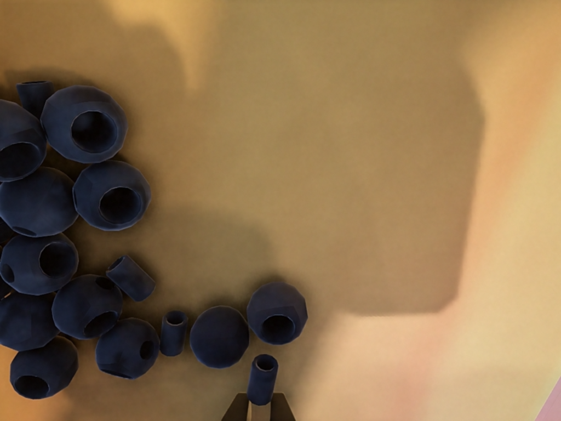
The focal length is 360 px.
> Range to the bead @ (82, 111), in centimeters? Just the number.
7.6
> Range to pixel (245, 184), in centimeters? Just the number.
10.1
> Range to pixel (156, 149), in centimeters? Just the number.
9.7
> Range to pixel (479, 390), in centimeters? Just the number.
13.2
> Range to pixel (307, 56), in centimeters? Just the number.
8.9
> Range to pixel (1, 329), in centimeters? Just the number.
9.5
